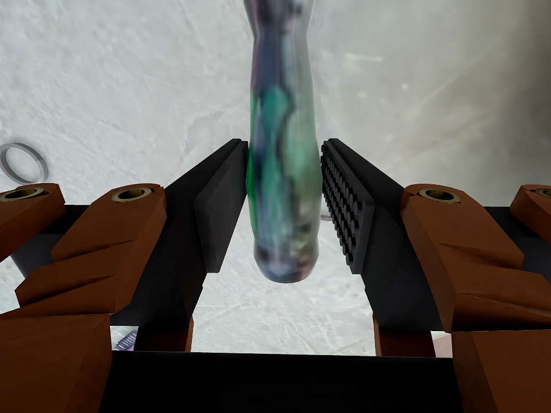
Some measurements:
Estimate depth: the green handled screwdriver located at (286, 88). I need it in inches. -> 3.1 in
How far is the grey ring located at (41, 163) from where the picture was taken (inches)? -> 6.4 in
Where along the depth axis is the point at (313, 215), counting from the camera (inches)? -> 3.8 in
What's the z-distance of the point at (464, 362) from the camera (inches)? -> 0.7 in
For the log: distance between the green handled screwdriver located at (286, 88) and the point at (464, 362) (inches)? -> 3.1 in
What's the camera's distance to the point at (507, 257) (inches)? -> 1.0 in
